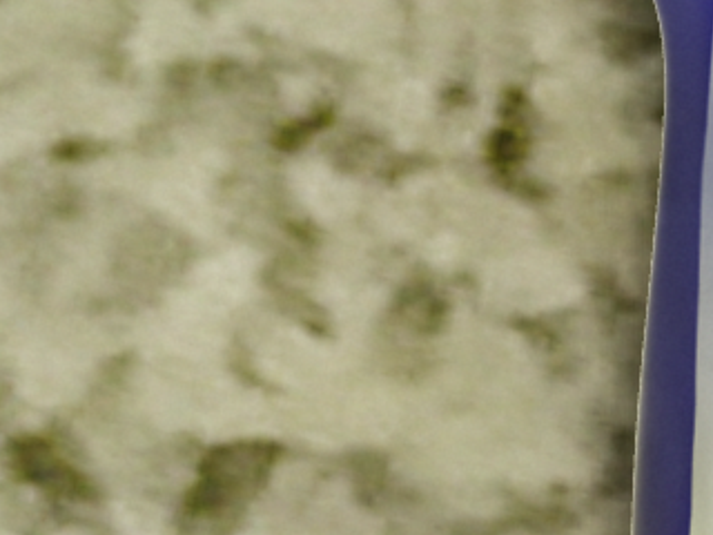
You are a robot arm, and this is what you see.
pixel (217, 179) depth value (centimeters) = 20.1
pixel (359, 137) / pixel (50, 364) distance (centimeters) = 3.0
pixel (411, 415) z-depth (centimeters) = 20.2
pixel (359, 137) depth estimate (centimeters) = 20.0
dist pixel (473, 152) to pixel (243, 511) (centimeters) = 3.4
